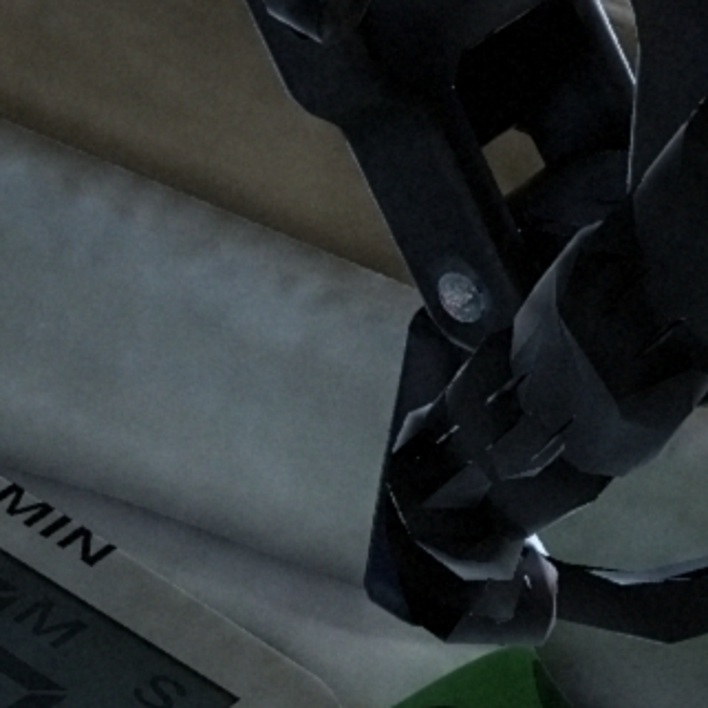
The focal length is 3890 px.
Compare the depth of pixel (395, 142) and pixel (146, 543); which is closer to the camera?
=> pixel (395, 142)
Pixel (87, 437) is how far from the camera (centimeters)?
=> 44.5 cm
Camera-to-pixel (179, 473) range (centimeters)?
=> 44.2 cm
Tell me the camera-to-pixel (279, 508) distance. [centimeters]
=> 43.8 cm
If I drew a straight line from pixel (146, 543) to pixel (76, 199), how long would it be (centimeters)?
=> 4.0 cm
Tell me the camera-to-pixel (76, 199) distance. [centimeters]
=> 43.1 cm
